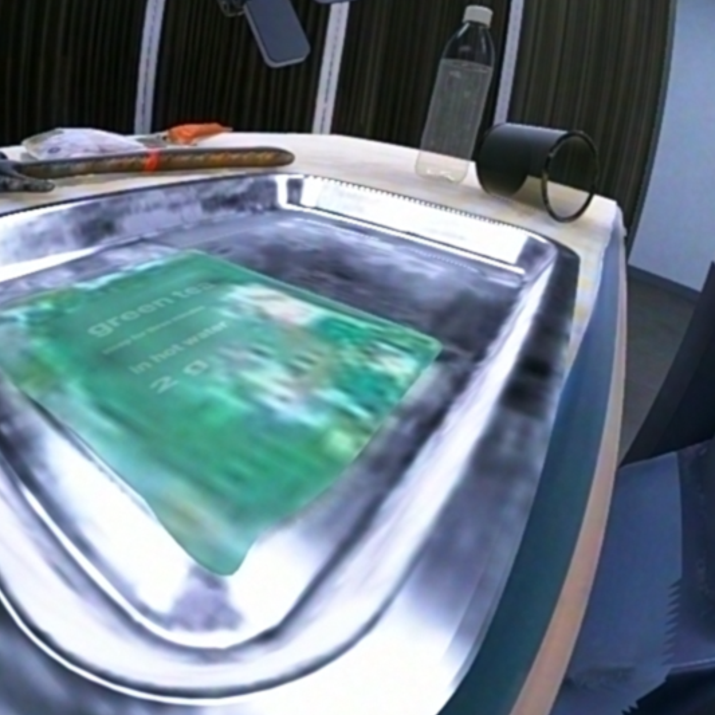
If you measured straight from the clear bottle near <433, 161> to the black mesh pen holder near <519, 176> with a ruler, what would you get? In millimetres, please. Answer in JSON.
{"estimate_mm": 121}
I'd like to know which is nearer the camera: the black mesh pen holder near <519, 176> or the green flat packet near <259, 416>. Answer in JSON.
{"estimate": "green flat packet"}
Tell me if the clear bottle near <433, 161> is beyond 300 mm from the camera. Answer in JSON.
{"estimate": true}
